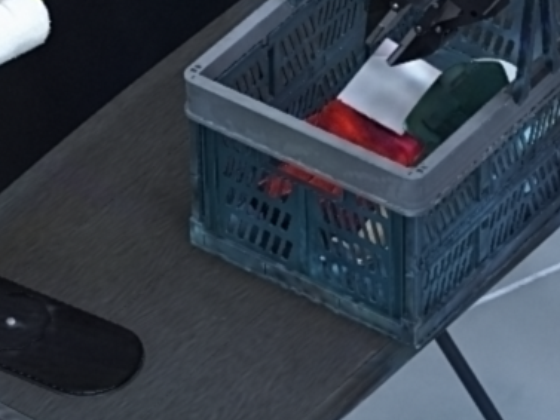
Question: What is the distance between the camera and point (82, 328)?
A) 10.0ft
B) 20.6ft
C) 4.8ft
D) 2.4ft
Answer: A)

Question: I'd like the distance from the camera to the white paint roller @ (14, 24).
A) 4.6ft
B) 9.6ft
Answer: B)

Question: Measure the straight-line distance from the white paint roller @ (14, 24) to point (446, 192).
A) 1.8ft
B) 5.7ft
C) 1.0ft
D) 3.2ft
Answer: C)

